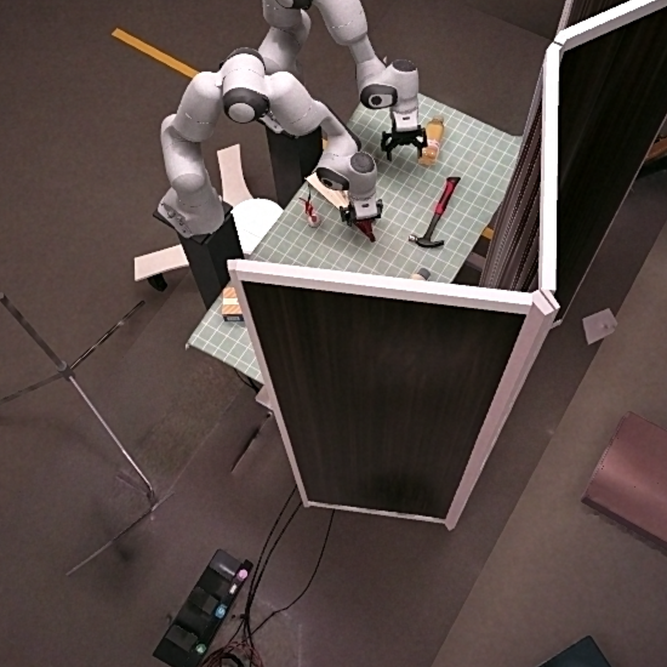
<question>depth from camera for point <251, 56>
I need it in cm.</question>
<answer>Close to 218 cm.</answer>
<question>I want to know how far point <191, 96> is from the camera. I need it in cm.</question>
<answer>About 218 cm from the camera.</answer>
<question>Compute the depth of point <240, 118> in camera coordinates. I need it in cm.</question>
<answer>The depth is 214 cm.</answer>
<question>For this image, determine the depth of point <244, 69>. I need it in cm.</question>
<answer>That's 214 cm.</answer>
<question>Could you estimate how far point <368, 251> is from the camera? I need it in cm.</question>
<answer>Approximately 264 cm.</answer>
